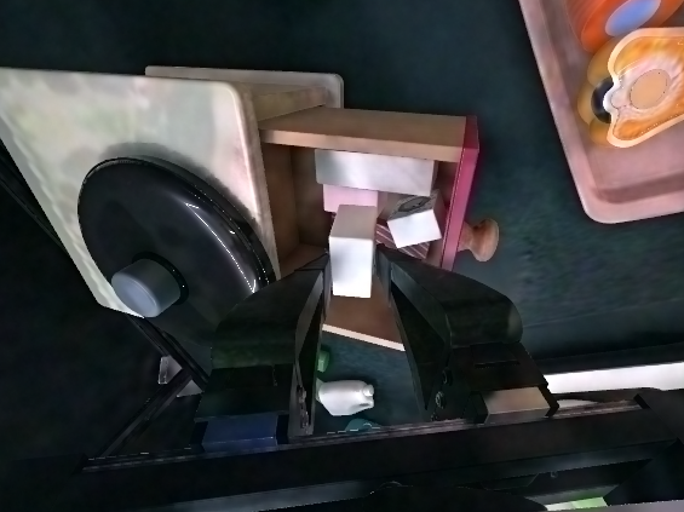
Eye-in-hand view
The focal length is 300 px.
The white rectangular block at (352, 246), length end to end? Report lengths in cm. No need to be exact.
~5 centimeters
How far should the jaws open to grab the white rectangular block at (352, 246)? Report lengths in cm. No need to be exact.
~2 centimeters
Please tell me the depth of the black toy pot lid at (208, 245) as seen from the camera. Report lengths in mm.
~129 millimeters
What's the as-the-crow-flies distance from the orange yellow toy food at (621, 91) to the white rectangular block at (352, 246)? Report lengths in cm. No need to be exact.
~14 centimeters
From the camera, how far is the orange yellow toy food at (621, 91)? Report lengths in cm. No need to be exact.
~14 centimeters
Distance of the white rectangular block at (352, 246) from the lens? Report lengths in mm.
~129 millimeters
